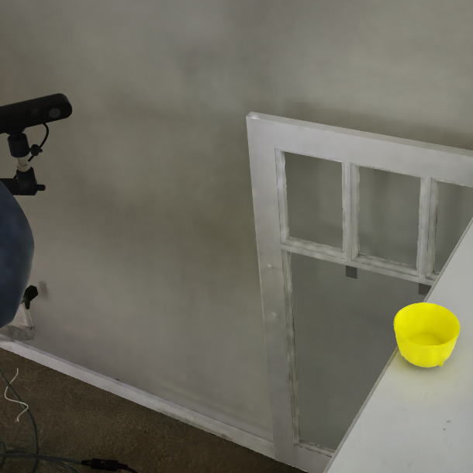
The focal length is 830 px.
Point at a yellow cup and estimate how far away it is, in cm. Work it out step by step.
Pixel: (426, 333)
Opposite edges: (426, 303), (426, 367)
Apparent size = 367 - 303 = 64 px
Real size ~ 6.0 cm
Distance from the camera = focal length * real size / apparent size = 830 * 6.0 / 64 = 77.8 cm
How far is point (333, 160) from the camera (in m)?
1.371
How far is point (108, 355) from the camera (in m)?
2.127
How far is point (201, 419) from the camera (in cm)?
204.8
